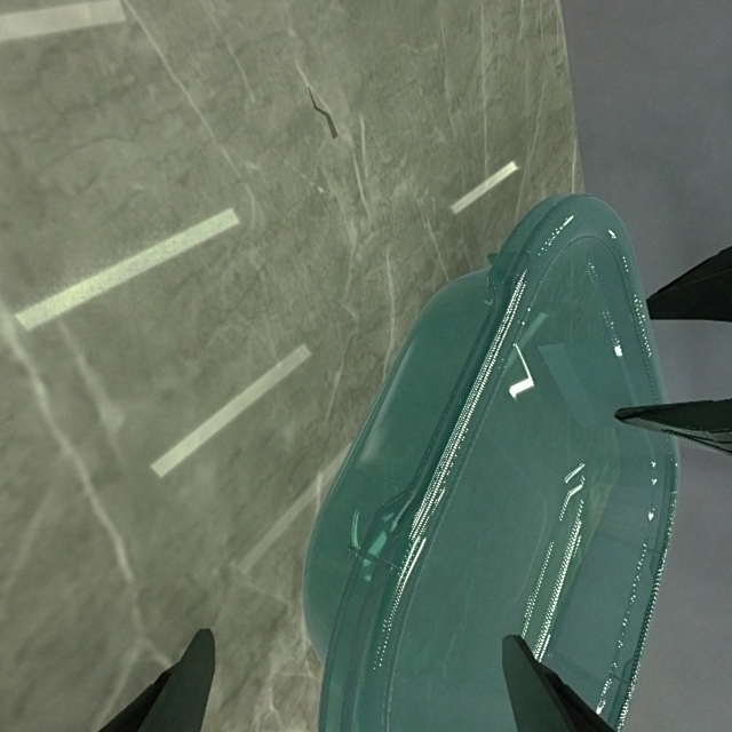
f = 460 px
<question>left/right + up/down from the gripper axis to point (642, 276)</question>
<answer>right: 26.8 centimetres / up: 17.2 centimetres</answer>
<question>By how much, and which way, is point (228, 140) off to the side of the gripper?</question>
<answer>left: 4.3 centimetres</answer>
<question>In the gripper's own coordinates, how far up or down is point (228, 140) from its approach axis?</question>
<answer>up: 16.5 centimetres</answer>
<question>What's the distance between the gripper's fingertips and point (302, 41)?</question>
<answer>21.1 centimetres</answer>
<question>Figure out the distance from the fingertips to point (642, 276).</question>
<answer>44.2 centimetres</answer>
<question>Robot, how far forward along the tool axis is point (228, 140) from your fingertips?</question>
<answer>1.6 centimetres</answer>
